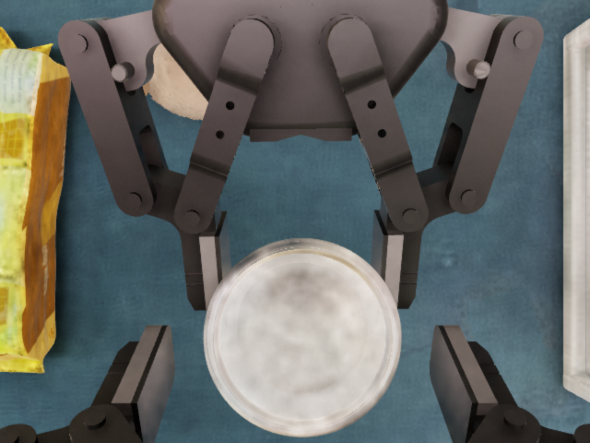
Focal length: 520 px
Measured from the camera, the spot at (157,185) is 17 centimetres away.
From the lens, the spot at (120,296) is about 32 centimetres away.
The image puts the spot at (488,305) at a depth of 31 centimetres.
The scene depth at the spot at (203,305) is 18 centimetres.
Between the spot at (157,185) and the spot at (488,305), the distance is 23 centimetres.
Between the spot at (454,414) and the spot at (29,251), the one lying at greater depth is the spot at (29,251).
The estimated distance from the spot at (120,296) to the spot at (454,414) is 23 centimetres.
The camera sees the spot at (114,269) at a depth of 32 centimetres.
